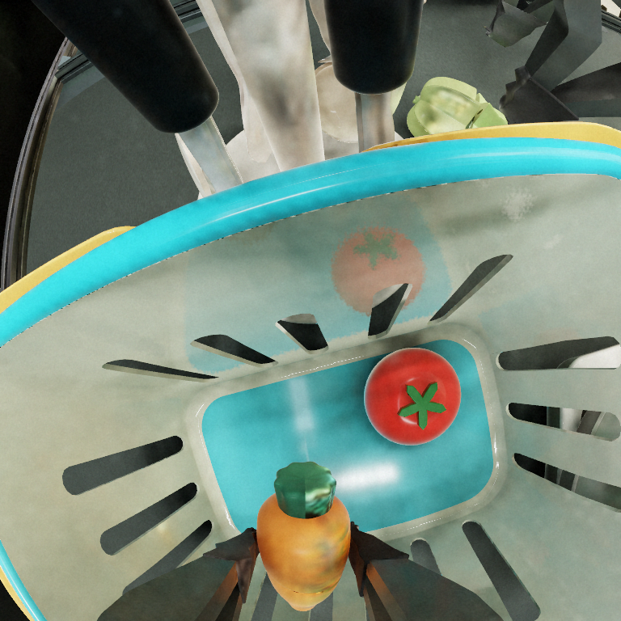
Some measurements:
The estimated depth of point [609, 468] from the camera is 76 mm.
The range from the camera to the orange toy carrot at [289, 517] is 90 mm.
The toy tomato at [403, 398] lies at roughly 125 mm from the camera.
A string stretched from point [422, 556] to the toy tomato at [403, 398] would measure 126 mm.
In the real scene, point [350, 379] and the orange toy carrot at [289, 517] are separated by 86 mm, point to point.
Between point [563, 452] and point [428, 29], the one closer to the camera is point [563, 452].
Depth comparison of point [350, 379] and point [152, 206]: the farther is point [152, 206].
